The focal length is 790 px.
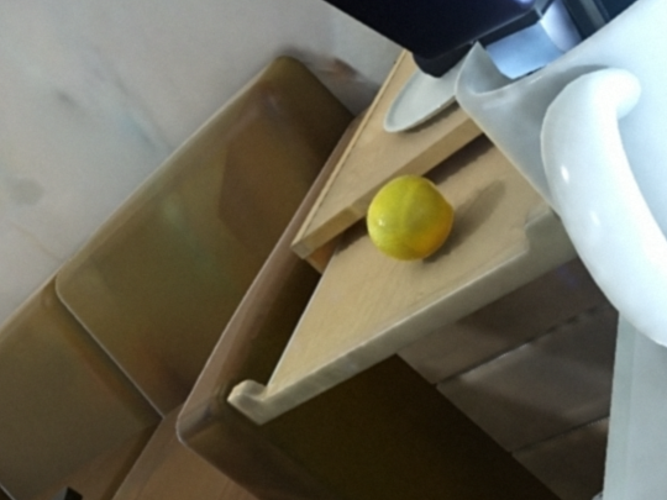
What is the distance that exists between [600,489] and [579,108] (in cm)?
92.8

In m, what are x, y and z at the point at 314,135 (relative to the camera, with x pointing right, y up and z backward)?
(-0.029, 0.186, -1.321)

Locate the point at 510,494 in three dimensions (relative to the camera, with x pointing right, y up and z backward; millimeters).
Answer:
(244, -340, -1059)

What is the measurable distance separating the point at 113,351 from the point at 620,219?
1.700 m

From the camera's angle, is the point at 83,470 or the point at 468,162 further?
the point at 83,470

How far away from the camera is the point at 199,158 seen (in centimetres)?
140.7

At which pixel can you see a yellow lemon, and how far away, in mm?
(415,233), 622 mm

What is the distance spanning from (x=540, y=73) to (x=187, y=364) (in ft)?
5.060

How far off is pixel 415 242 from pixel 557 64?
1.580ft

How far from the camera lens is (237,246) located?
1433 mm

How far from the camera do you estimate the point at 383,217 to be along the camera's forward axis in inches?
24.75

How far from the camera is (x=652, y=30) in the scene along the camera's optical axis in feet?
0.445

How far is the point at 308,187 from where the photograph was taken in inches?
51.56

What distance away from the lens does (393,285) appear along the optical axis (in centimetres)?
67.5

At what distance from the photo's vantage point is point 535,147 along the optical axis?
0.165 metres

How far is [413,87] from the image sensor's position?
3.109 ft

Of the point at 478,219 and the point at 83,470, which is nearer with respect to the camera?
the point at 478,219

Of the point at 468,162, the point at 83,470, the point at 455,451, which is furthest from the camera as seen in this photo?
the point at 83,470
